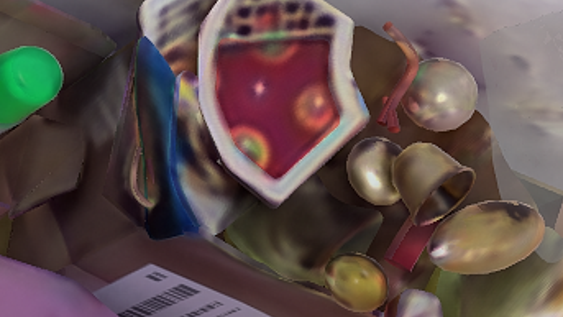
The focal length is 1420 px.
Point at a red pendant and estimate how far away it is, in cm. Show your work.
Position in the image: (294, 55)
Endpoints: (216, 153), (335, 8)
Span in pixels = sqrt((335 - 216)**2 + (153 - 8)**2) = 188 px
Physical span ~ 7.1 cm
Distance = focal length * physical span / span in pixels = 1420 * 7.1 / 188 = 53.6 cm
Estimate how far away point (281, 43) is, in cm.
53.3
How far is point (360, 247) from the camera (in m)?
0.557
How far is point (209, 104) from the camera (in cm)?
52.7
